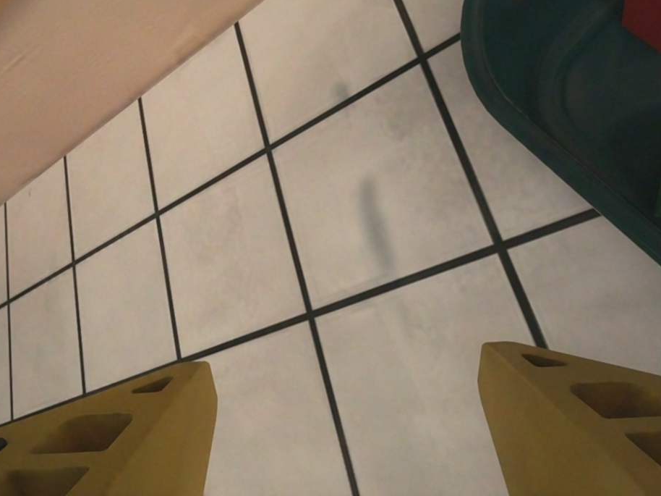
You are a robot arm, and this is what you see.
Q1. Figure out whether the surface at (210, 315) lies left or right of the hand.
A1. left

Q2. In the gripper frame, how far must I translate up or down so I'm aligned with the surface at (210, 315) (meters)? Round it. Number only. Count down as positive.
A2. 0.10

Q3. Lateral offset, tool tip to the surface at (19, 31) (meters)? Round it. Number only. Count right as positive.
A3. -0.18

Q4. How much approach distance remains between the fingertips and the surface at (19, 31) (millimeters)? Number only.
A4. 215

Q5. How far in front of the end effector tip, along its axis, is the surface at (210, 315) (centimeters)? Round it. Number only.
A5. 14

